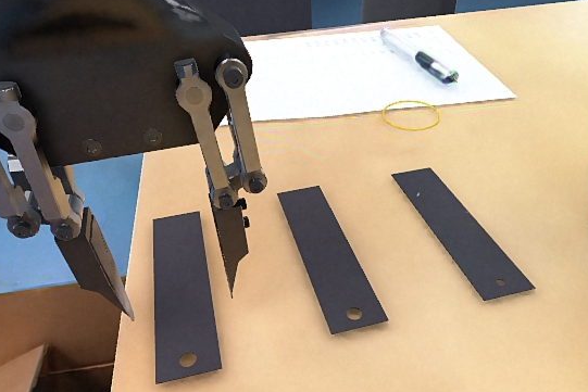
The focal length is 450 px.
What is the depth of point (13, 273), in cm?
134.4
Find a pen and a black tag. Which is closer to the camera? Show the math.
Pen: pixel (448, 74), depth ~ 42.5 cm
Black tag: pixel (188, 294), depth ~ 24.9 cm
Comparison: 24.9 < 42.5
Closer: black tag
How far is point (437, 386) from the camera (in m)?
0.208
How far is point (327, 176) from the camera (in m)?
0.337
